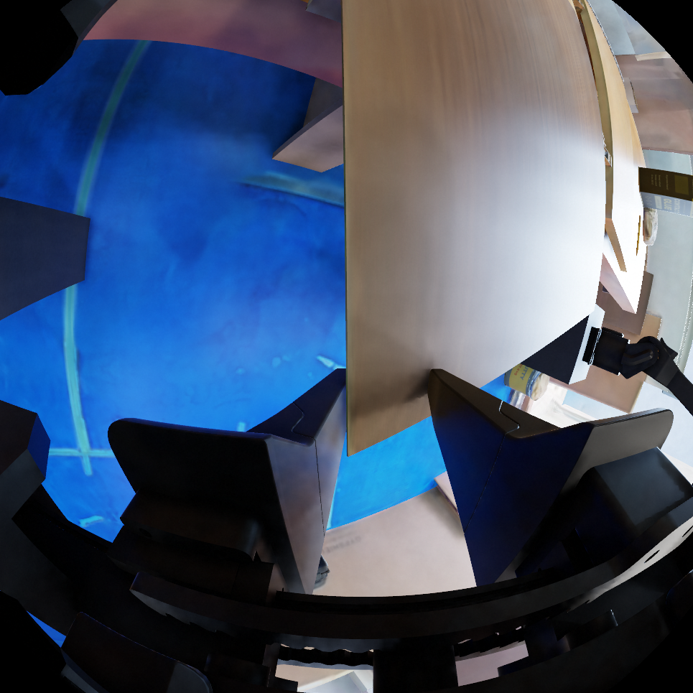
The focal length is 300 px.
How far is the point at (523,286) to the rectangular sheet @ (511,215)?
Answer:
3.9 centimeters
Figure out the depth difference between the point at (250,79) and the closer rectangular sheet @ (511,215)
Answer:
40.7 centimeters
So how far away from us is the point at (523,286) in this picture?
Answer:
13.2 centimeters
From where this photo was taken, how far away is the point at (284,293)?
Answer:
75.8 centimeters
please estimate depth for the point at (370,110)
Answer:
6.0 centimeters
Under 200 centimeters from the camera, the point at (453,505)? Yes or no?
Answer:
Yes
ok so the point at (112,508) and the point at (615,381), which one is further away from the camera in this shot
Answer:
The point at (615,381)
